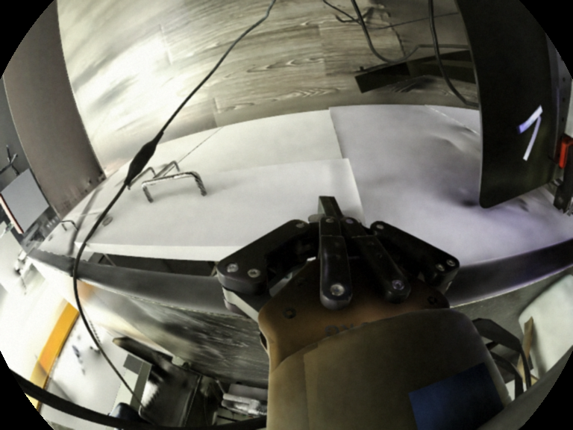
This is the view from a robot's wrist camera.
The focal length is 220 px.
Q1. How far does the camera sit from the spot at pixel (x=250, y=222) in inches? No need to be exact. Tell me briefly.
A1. I'd estimate 8 inches.

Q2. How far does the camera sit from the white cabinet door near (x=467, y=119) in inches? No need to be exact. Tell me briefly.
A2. I'd estimate 21 inches.

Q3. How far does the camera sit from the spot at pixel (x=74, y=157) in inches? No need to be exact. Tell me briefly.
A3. I'd estimate 43 inches.

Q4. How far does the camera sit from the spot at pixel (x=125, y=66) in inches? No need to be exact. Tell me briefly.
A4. I'd estimate 28 inches.

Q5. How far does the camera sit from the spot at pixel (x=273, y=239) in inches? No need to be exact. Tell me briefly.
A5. I'd estimate 4 inches.

